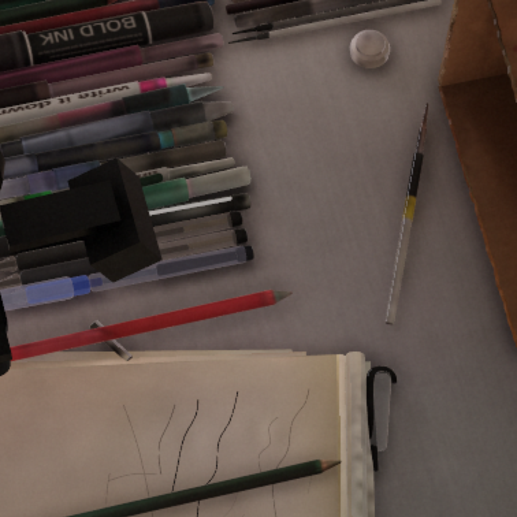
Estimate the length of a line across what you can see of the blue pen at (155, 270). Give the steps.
Actual size ≈ 8.6 cm
Endpoints: (72, 287), (254, 251)
Size in the image = √((254 - 72)² + (287 - 251)²) = 186 px
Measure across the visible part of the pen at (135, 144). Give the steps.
Actual size ≈ 9.2 cm
Endpoints: (35, 162), (226, 128)
Size in the image = √((226 - 35)² + (162 - 128)²) = 194 px
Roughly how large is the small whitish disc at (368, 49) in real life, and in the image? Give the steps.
Actual size ≈ 1.9 cm
Endpoints: (350, 49), (389, 49)
Size in the image = 389 - 350 = 39 px
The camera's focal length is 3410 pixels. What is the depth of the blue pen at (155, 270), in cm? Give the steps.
Distance from the camera = focal length × actual size / size in the image = 3410 × 8.6 / 186 = 157.7 cm
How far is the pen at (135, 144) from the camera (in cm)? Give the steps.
Distance from the camera = focal length × actual size / size in the image = 3410 × 9.2 / 194 = 161.7 cm
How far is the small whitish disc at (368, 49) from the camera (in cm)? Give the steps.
Distance from the camera = focal length × actual size / size in the image = 3410 × 1.9 / 39 = 166.1 cm
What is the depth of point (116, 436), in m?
1.541
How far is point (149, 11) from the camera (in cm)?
164.5
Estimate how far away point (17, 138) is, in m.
1.620
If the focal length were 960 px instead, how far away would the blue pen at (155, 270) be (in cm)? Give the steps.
Distance from the camera = focal length × actual size / size in the image = 960 × 8.6 / 186 = 44.4 cm
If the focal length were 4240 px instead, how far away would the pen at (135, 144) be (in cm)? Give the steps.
Distance from the camera = focal length × actual size / size in the image = 4240 × 9.2 / 194 = 201.1 cm
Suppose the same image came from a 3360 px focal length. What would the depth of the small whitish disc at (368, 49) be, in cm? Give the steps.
Distance from the camera = focal length × actual size / size in the image = 3360 × 1.9 / 39 = 163.7 cm
